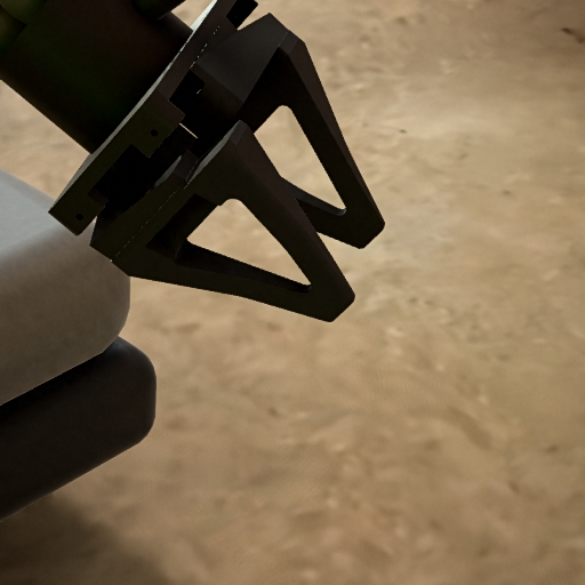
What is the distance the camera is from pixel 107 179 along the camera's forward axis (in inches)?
27.36

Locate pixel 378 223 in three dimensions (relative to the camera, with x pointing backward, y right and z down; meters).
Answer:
(-0.720, 0.032, -0.026)

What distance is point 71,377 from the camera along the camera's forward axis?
111.4cm

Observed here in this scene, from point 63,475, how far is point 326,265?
1.574 ft

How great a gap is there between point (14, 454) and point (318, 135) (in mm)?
427

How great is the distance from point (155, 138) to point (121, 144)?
0.041ft

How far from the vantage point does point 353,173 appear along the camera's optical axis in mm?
712

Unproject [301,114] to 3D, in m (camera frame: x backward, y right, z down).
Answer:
(-0.707, 0.003, -0.065)

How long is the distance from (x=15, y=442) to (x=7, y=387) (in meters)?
0.04

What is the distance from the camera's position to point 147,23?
664 millimetres

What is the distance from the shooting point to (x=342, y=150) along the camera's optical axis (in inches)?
27.95

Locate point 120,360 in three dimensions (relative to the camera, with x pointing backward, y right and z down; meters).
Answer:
(-1.134, -0.100, 0.040)

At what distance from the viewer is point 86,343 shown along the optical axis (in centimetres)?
109.0

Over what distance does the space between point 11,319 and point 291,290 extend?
0.40 meters

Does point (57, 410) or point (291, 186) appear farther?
point (57, 410)

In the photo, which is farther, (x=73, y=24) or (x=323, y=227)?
(x=323, y=227)

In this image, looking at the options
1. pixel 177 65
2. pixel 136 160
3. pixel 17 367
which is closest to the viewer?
pixel 177 65

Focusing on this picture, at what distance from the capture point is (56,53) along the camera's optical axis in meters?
0.66

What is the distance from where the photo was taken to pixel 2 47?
67.0 centimetres

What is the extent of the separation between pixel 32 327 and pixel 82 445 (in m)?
0.09

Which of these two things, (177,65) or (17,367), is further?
(17,367)

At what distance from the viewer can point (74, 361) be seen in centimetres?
109.5

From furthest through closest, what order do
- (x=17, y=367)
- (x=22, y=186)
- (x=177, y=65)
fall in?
1. (x=22, y=186)
2. (x=17, y=367)
3. (x=177, y=65)
